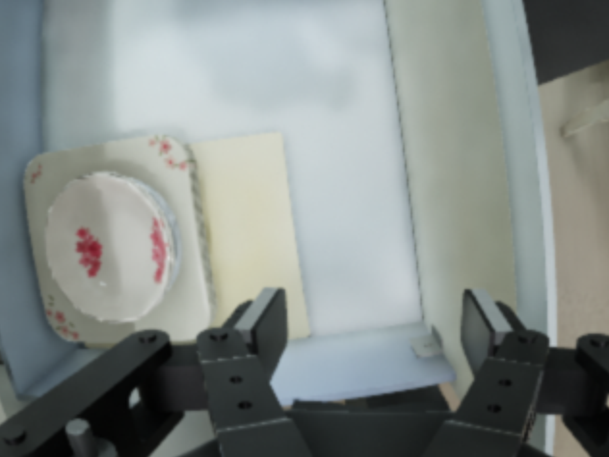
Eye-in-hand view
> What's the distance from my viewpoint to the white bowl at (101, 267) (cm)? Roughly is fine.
That's 48 centimetres.
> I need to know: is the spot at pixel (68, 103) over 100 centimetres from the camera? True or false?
False
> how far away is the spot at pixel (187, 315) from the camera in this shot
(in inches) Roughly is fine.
20 inches, roughly.
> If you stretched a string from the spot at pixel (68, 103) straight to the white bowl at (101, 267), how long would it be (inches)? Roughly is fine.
It's about 9 inches.
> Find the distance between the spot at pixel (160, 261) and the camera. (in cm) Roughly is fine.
47 centimetres or so.
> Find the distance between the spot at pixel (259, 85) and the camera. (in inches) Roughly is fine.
Around 20 inches.
